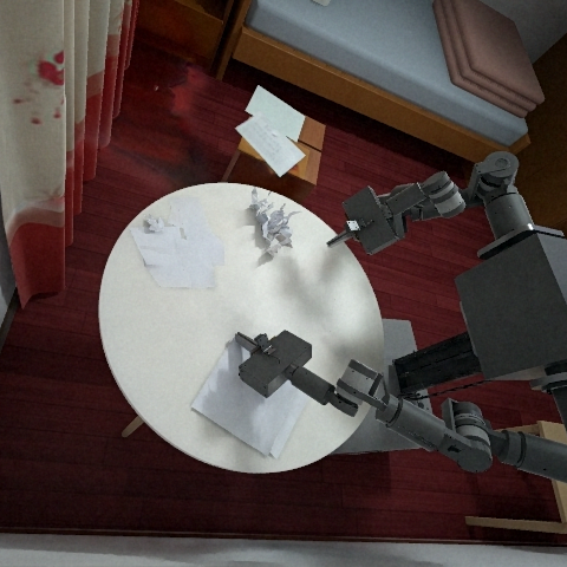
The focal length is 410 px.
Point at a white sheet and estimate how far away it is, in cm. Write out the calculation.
Position in the image: (279, 115)
Endpoints: (251, 97), (301, 128)
Size in pixels = sqrt((301 - 251)^2 + (128 - 97)^2) = 59 px
Physical size ≈ 26.7 cm
Depth = focal length * physical size / size in pixels = 410 * 26.7 / 59 = 185.5 cm
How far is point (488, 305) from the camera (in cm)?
103.9
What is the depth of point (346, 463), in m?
1.827
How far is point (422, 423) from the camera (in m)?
0.784
